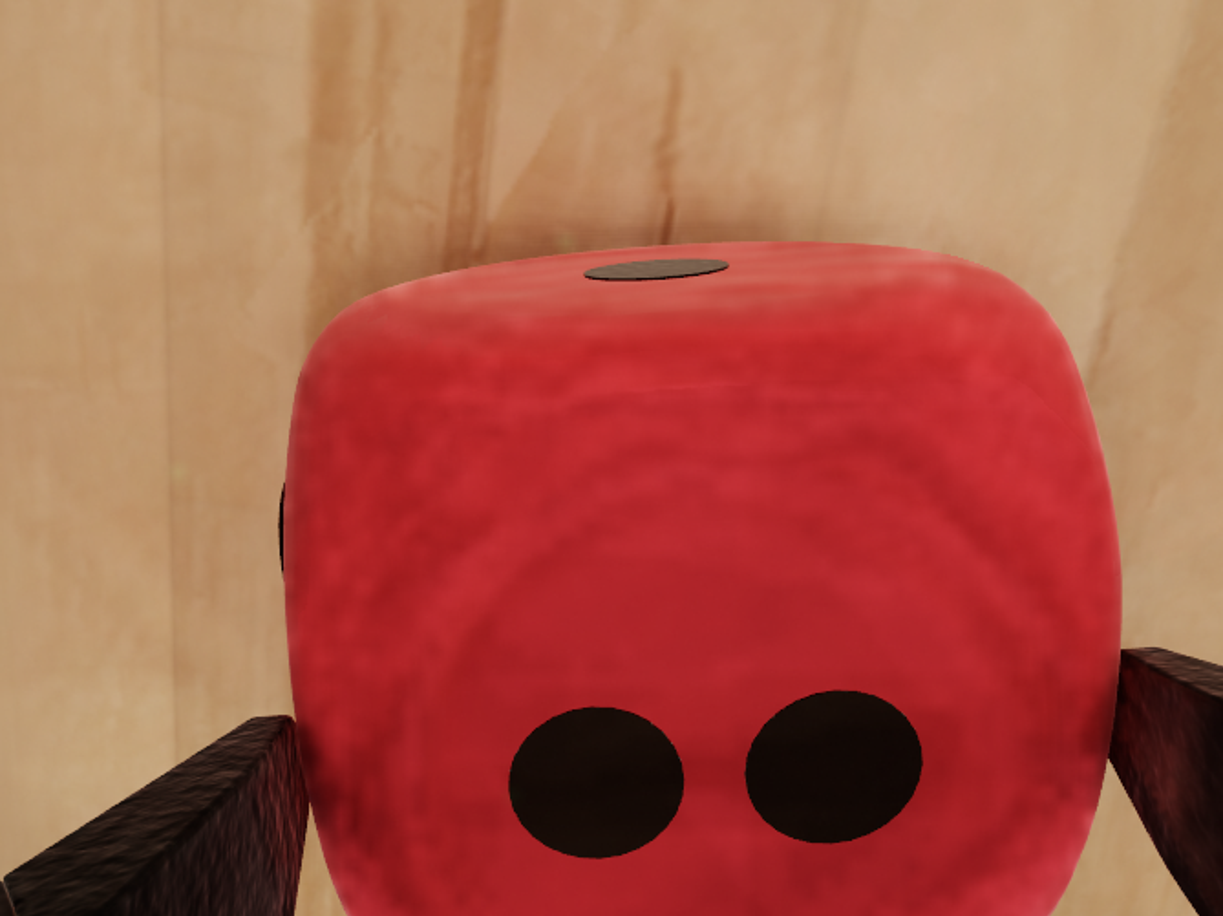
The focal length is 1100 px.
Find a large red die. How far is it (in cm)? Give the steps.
Pixel: (728, 617)
Edge pixels: (290, 683), (1122, 617)
Span in pixels = √((1122 − 290)² + (683 − 617)²) = 835 px
Actual span ≈ 7.5 cm
Distance = focal length × actual span ÷ span in pixels = 1100 × 7.5 ÷ 835 = 9.9 cm
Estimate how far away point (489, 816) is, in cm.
10.4
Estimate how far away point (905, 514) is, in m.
0.093
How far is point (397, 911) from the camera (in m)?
0.109
